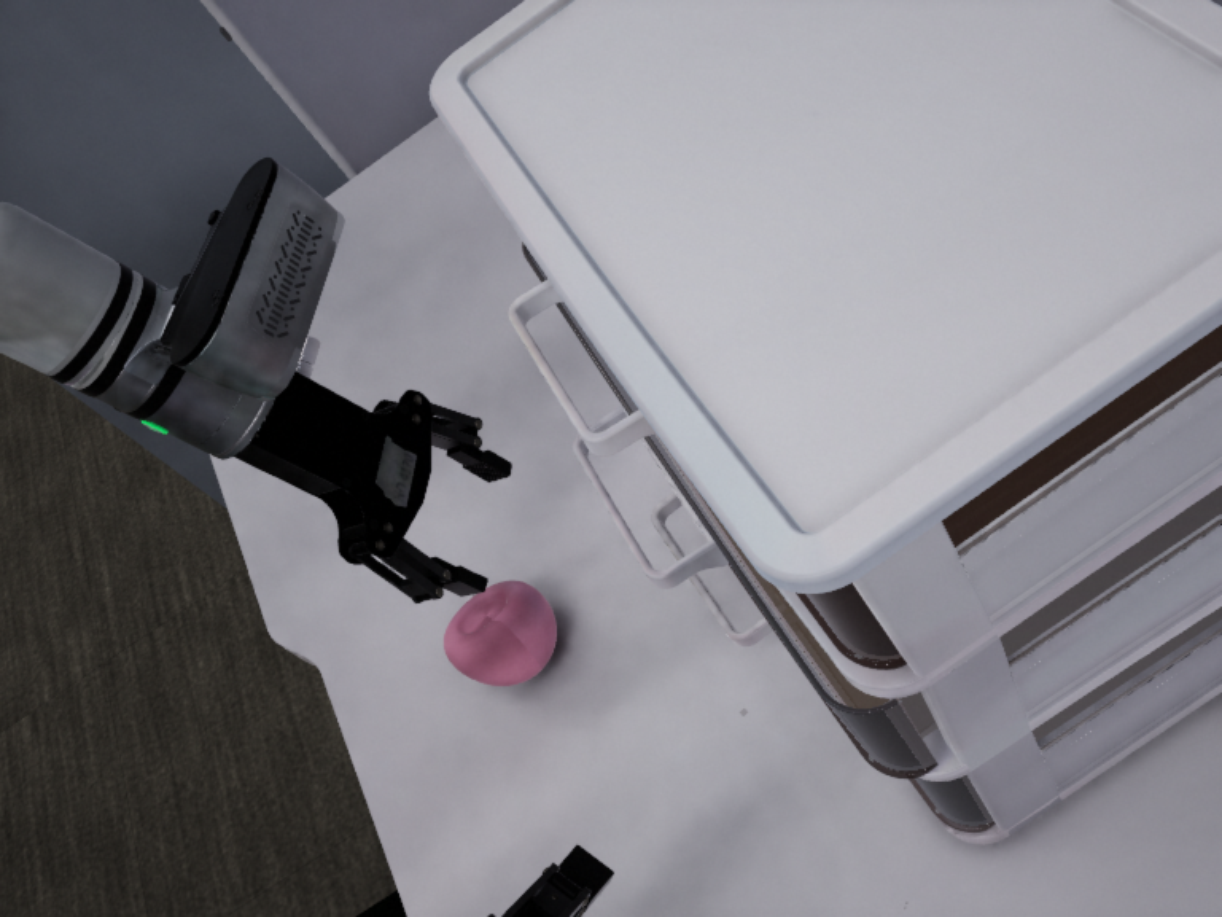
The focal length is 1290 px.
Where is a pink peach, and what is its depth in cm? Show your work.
Location: (500, 639)
Edges: (465, 674), (544, 596)
Size in pixels = √((544 − 465)² + (674 − 596)²) = 111 px
True size ≈ 6.3 cm
Depth = focal length × true size / size in pixels = 1290 × 6.3 / 111 = 73.2 cm
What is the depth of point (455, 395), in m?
0.909
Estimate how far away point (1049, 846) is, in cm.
60.1
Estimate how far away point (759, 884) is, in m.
0.647
